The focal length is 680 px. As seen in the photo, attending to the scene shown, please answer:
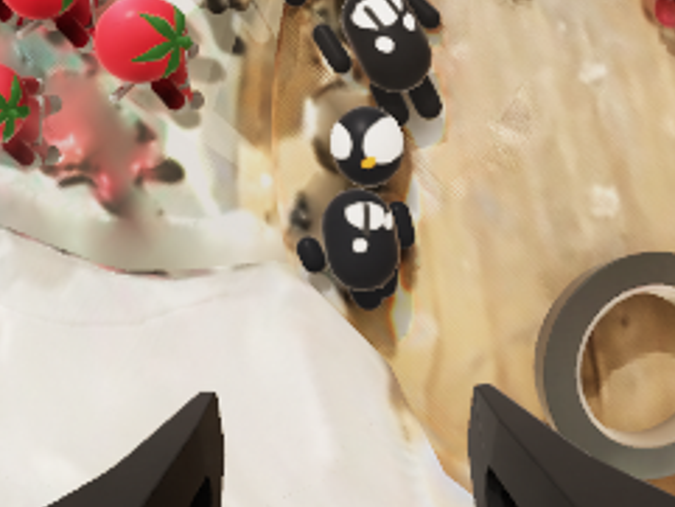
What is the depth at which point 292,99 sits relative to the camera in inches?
7.84

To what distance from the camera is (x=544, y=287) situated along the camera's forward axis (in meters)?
0.19

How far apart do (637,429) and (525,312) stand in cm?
4.9

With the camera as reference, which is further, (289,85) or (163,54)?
(289,85)

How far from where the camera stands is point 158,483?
0.246 feet

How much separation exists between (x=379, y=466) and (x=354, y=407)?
0.02m

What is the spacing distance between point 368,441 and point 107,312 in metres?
0.09

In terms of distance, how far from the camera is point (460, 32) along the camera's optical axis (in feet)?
0.64

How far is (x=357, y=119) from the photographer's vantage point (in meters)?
0.18

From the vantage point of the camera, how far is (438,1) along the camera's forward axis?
195 millimetres

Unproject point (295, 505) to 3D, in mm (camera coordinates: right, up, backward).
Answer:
(-9, -58, -149)

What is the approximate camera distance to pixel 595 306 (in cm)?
16.7

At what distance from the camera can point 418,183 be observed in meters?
0.19

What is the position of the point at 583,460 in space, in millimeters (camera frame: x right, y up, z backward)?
(30, -26, -77)

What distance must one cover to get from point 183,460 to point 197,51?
164 millimetres
